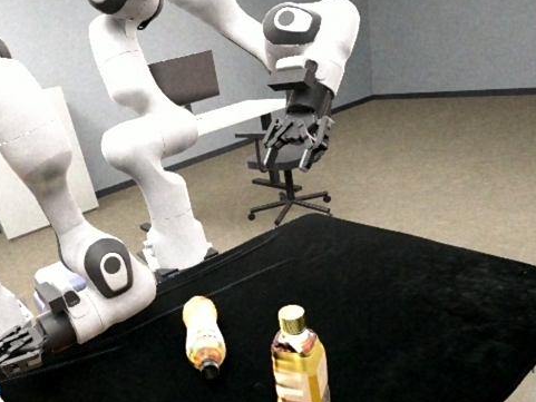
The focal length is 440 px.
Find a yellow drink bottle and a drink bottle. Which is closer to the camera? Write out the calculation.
Yellow drink bottle: pixel (296, 388), depth ≈ 53.7 cm
Drink bottle: pixel (207, 341), depth ≈ 74.8 cm
Comparison: 53.7 < 74.8
Closer: yellow drink bottle
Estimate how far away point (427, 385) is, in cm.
64.6
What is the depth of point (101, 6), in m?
0.936
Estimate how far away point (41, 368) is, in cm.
88.6
